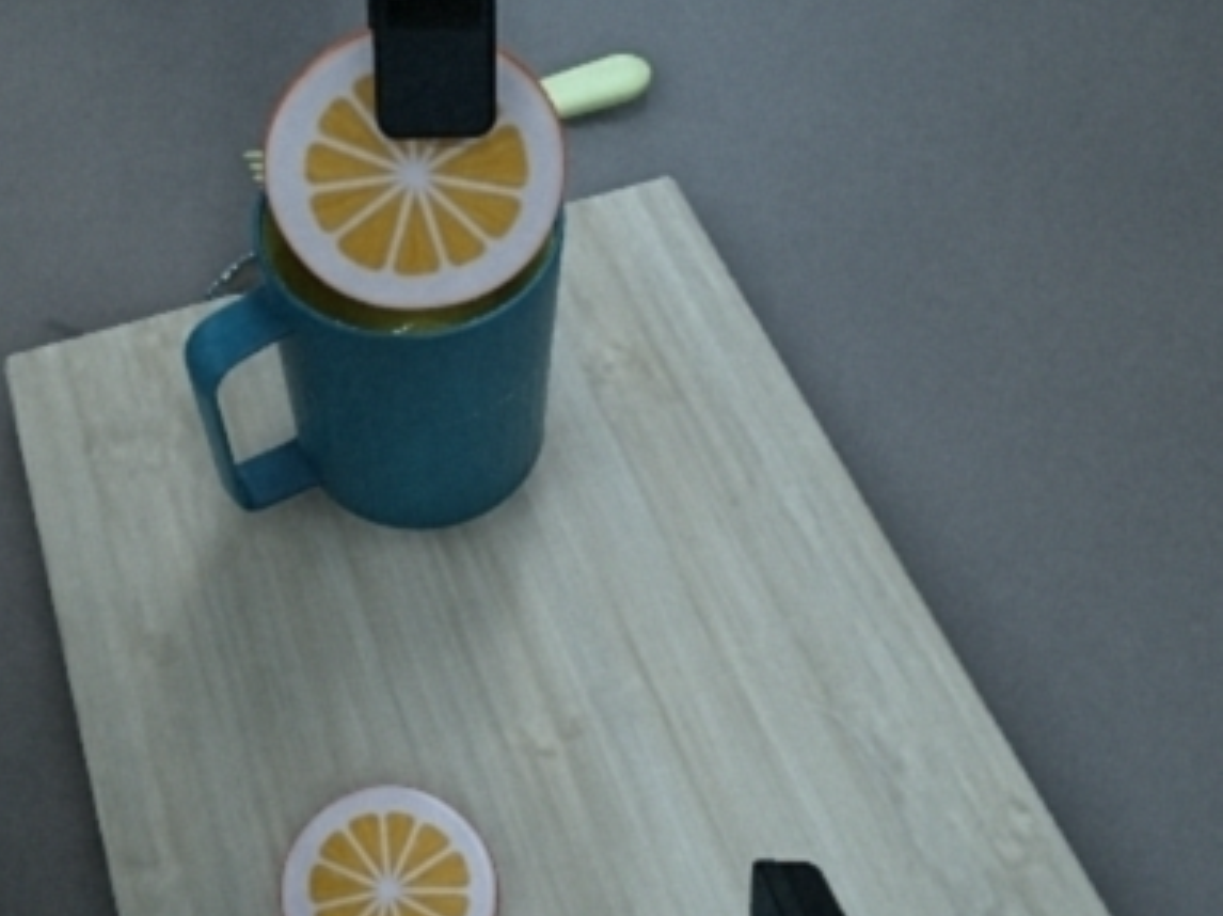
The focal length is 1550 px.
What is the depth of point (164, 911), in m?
0.397
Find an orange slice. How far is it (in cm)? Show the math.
Location: (379, 232)
Edges: (263, 152), (563, 196)
Size in pixels = √((563 - 263)² + (196 - 152)²) = 303 px
True size ≈ 5.7 cm
Distance from the camera = focal length · true size / size in pixels = 1550 · 5.7 / 303 = 29.2 cm
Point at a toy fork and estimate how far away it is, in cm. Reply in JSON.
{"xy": [600, 94], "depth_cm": 58.2}
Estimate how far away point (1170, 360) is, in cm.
51.0
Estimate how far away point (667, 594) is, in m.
0.445
